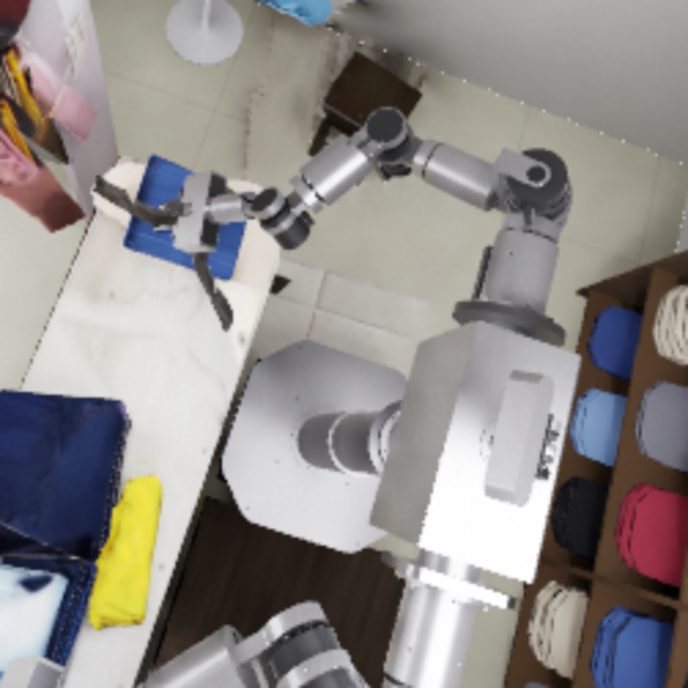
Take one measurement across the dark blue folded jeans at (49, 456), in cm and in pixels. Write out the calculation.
True size: about 22.9 cm
Edges: (34, 539), (61, 394)
Size in the image = sqrt((61 - 34)^2 + (539 - 394)^2) = 147 px
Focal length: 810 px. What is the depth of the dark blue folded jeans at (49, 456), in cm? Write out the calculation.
Distance = focal length * true size / size in the image = 810 * 22.9 / 147 = 126.2 cm
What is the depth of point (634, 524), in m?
2.342
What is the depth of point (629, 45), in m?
2.795
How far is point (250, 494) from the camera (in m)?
2.434
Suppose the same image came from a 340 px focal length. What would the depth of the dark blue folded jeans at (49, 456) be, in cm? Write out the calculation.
Distance = focal length * true size / size in the image = 340 * 22.9 / 147 = 53.0 cm
